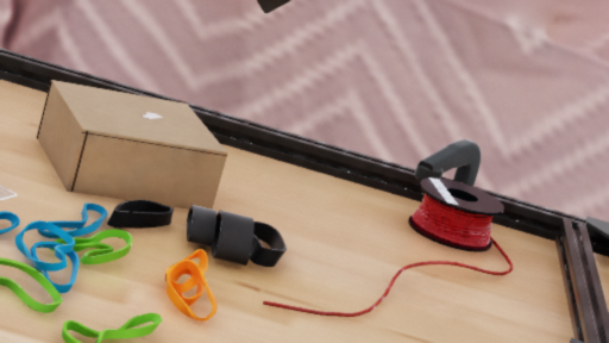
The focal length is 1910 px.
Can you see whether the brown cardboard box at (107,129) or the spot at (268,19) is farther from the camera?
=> spot at (268,19)
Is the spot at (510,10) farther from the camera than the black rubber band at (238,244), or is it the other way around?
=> spot at (510,10)
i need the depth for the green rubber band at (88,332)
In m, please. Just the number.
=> 1.07
